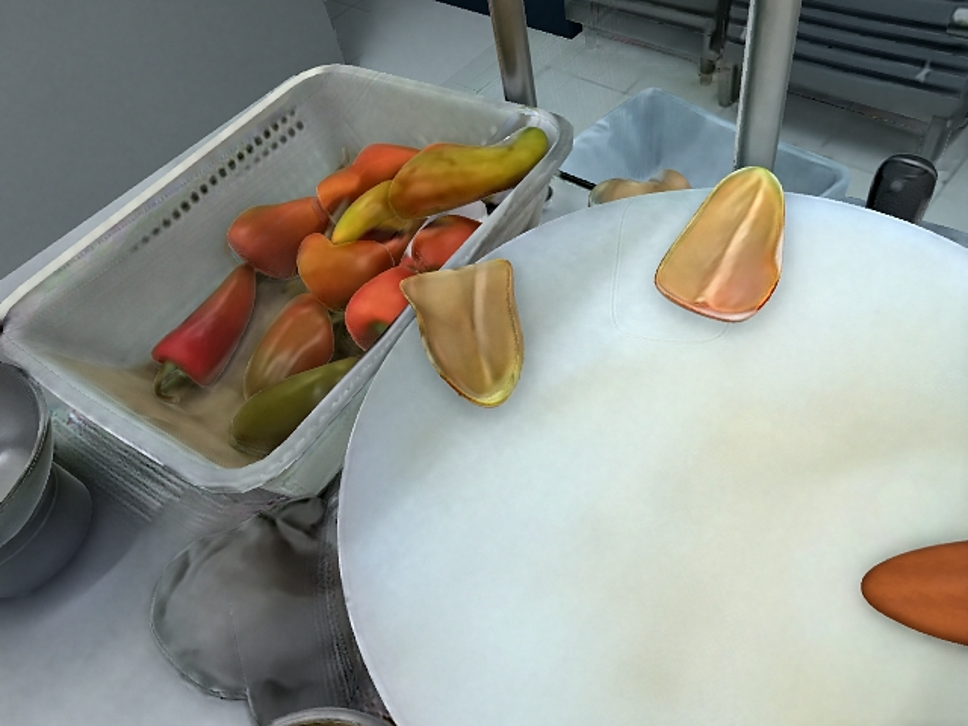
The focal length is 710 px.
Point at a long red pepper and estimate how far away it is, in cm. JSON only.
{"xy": [206, 341], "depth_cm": 54.4}
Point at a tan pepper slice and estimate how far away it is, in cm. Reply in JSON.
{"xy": [490, 357], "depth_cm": 37.8}
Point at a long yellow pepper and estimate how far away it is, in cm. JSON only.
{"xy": [492, 170], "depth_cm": 49.9}
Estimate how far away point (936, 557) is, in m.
0.278
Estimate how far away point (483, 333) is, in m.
0.391
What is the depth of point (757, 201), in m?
0.409
